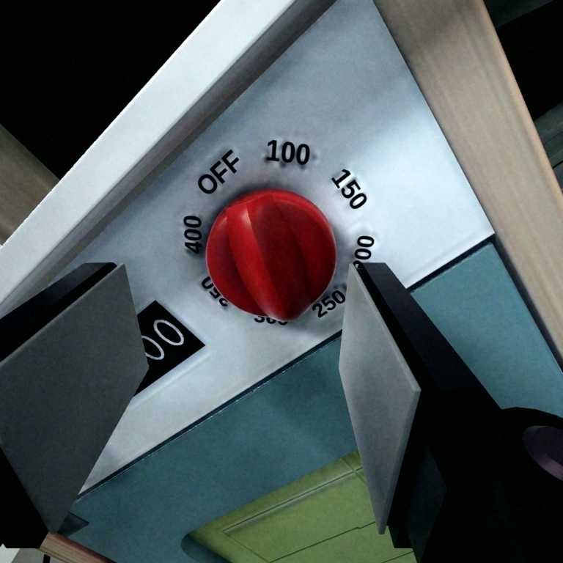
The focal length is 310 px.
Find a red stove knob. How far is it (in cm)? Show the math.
Location: (252, 245)
Edge pixels: (210, 232), (334, 273)
Span in the image = √((334 - 210)² + (273 - 232)²) = 131 px
Real span ≈ 3.7 cm
Distance from the camera = focal length × real span / span in the image = 310 × 3.7 / 131 = 8.8 cm
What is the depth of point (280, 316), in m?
0.09
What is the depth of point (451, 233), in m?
0.10
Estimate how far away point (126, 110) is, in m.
0.07
